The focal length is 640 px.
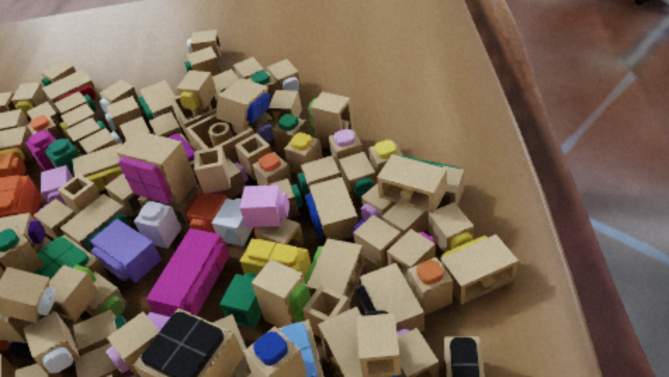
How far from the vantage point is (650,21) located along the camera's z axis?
1.02m

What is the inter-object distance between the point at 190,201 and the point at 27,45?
0.469 feet

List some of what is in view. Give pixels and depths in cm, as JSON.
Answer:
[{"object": "magenta brick", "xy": [186, 277], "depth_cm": 16.4}, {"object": "beige brick", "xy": [160, 179], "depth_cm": 17.5}]

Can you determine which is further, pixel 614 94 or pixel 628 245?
pixel 614 94

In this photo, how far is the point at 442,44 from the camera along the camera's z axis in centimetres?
23.8

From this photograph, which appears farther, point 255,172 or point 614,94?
point 614,94

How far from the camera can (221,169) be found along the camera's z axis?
176 millimetres

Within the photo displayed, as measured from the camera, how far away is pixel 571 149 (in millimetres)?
848

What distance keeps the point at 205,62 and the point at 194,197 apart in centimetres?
6.8

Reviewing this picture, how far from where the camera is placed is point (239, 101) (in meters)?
0.19

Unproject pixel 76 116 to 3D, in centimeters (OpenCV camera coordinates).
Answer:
(-8.8, -2.5, 22.0)

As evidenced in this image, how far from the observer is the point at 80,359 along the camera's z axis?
15.2 cm

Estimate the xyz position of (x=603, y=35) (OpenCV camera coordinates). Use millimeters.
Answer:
(420, -238, 1009)

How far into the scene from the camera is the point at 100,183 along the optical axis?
0.20 metres

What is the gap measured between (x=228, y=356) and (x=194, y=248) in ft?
0.13

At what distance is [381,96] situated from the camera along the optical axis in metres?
0.22

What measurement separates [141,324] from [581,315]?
0.337 feet

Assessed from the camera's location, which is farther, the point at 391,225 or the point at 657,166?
the point at 657,166
